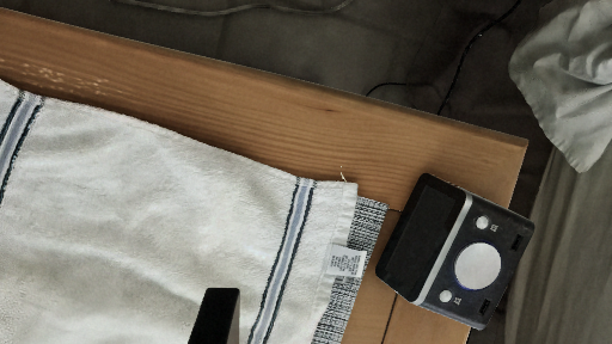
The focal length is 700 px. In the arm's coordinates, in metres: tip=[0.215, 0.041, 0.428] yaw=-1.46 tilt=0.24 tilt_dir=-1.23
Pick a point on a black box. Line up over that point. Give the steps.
Black box: at (481, 245)
Spot straight below the gripper: (224, 113)
Error right in the image ~ 0.193 m
Error up in the image ~ -0.094 m
Image right, in the arm's axes = (cos(yaw), sin(yaw)) = (cos(-1.46), sin(-1.46)) = (0.111, -0.994)
Image up, in the arm's axes = (-sin(yaw), cos(yaw)) = (0.994, 0.111)
Move = error right * image right + error up * image up = 0.193 * (0.111, -0.994) + (-0.094) * (0.994, 0.111) = (-0.072, -0.202) m
Goal = tip + move = (0.215, 0.041) + (-0.072, -0.202) = (0.143, -0.161) m
Length of the move = sqrt((-0.072)**2 + (-0.202)**2) = 0.214 m
Lined up to begin with (within 0.02 m)? 0.214 >= 0.02, so no
